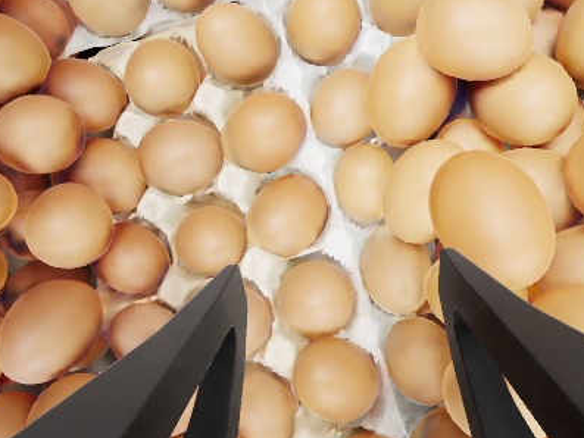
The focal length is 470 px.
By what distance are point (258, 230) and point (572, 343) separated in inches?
8.09

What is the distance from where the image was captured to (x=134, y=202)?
280mm

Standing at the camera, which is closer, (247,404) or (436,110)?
(436,110)

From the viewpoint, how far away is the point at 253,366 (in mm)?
293

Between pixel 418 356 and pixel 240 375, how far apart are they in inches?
5.84

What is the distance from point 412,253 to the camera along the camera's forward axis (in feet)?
0.79

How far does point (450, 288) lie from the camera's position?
102 mm

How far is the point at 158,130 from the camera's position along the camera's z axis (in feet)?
0.87

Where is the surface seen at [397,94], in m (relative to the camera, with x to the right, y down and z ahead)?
(0.049, -0.057, 0.207)

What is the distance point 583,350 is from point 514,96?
0.16 m

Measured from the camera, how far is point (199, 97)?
27.0 centimetres

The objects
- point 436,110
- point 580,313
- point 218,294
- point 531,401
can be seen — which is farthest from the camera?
point 436,110

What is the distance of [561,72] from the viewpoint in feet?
0.63

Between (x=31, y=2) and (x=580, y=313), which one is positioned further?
(x=31, y=2)

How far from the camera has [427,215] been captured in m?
0.21

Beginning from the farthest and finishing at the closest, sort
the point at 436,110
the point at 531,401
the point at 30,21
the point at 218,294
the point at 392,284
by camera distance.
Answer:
the point at 30,21 → the point at 392,284 → the point at 436,110 → the point at 218,294 → the point at 531,401

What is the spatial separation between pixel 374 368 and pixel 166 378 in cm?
20.2

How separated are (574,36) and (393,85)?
0.269 ft

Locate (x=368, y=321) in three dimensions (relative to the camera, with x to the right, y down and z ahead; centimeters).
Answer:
(4.2, 5.5, 25.2)

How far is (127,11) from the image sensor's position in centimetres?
27.3

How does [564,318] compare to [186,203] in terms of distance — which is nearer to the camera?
[564,318]

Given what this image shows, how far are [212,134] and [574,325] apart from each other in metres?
0.20

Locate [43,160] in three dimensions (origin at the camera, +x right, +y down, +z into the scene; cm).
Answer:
(-12.3, -3.0, 24.5)
